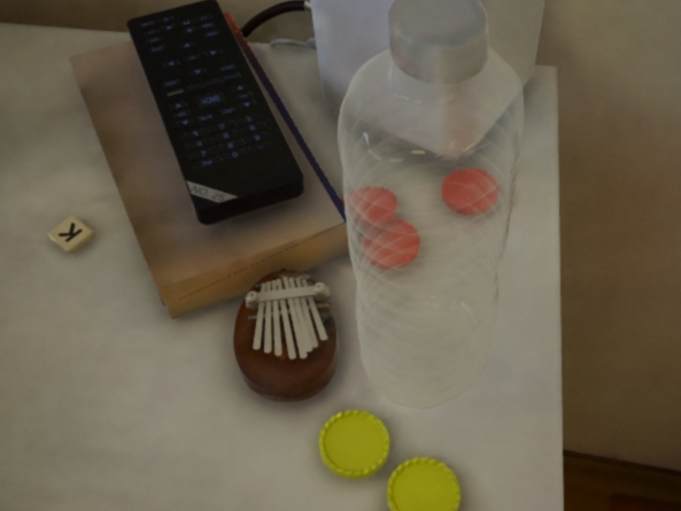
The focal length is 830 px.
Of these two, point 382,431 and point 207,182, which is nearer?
point 382,431

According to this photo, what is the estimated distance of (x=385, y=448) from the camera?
0.37 meters

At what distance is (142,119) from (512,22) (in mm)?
209

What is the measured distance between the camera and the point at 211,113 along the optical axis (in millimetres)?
433

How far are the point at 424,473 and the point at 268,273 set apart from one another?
12.9 cm

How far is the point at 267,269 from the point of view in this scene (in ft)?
1.37

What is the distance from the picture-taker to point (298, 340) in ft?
1.24

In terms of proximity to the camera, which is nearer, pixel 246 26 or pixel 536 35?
pixel 536 35

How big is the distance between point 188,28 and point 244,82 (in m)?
0.06

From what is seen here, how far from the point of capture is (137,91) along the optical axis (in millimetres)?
481

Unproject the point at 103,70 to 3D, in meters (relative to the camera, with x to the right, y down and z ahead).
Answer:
(-0.141, -0.110, 0.493)

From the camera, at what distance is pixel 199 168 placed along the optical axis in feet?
1.34

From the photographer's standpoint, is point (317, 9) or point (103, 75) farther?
point (103, 75)

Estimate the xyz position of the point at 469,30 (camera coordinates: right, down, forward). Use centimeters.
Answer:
(3.7, -6.5, 24.0)

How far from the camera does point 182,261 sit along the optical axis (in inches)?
15.89

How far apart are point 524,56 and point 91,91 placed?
0.25 m

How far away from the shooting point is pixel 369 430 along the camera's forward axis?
373mm
